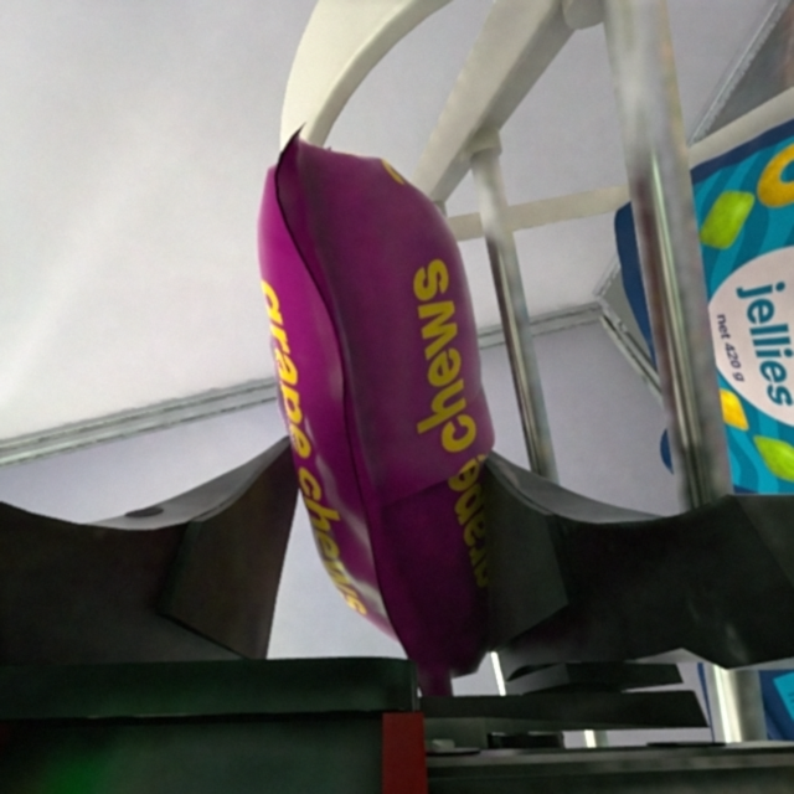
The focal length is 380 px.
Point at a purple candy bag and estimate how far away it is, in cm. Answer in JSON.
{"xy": [374, 481], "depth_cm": 8.2}
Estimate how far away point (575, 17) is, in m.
0.07
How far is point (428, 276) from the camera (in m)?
0.09
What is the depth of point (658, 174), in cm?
6.3
